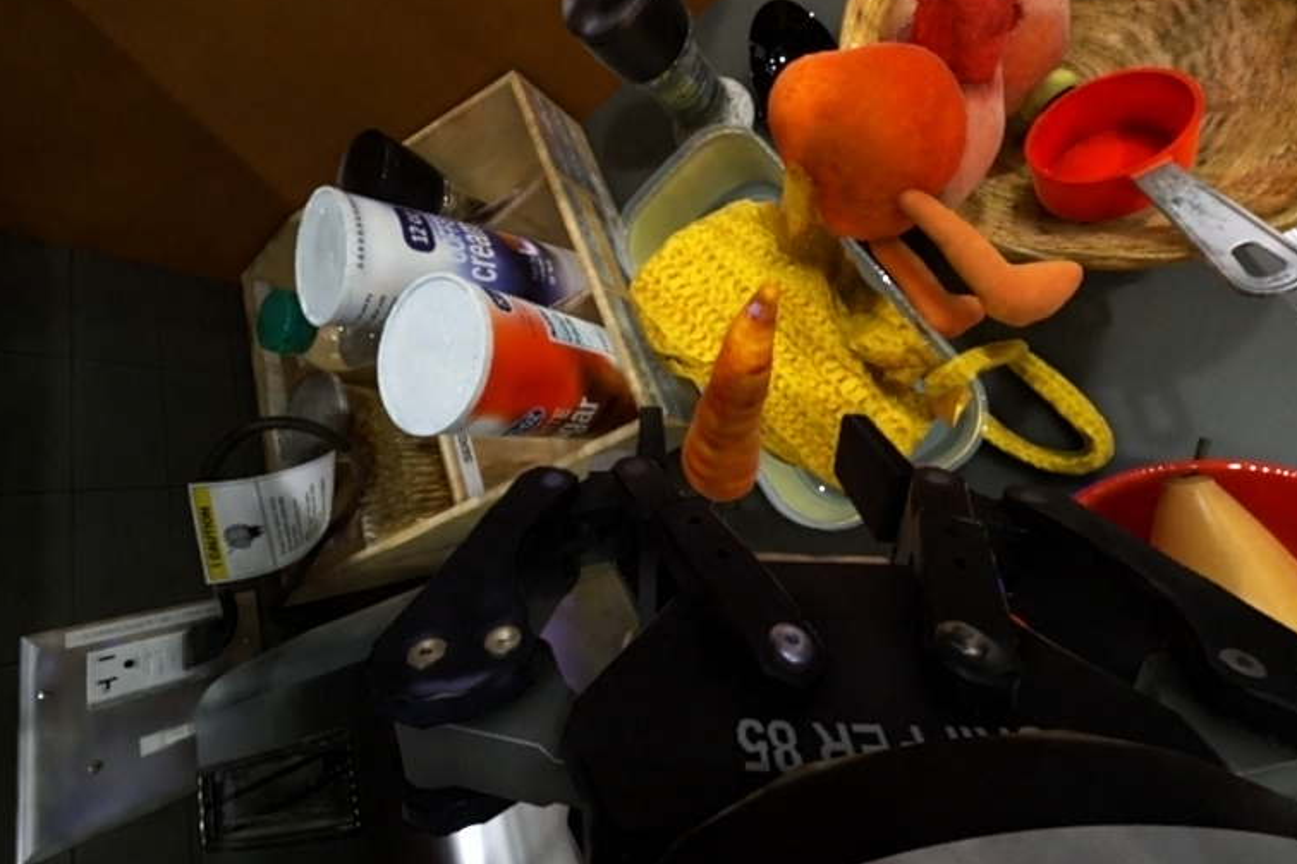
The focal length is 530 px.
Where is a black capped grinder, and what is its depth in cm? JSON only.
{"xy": [634, 16], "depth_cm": 26.5}
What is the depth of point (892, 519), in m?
0.136
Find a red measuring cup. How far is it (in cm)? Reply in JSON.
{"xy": [1143, 121], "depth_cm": 25.4}
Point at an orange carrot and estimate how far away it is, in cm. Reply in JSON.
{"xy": [720, 438], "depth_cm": 21.2}
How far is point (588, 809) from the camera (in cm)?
6.0
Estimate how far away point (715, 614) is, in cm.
7.9
